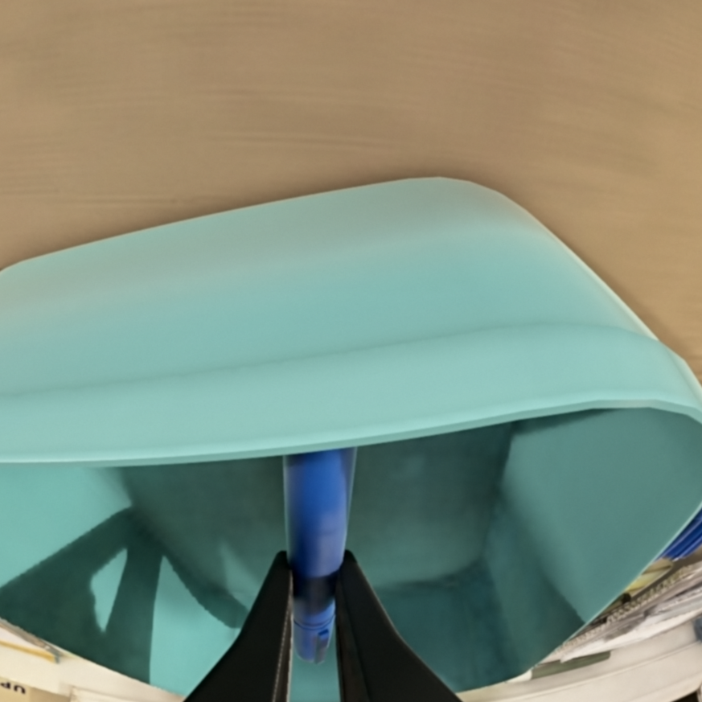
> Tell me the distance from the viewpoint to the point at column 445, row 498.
~130 mm.
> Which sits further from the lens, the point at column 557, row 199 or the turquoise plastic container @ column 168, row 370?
The point at column 557, row 199.
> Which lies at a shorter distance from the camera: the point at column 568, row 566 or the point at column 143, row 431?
The point at column 143, row 431.
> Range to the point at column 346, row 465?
~71 mm.
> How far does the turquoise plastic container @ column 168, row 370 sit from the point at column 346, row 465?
~40 mm.
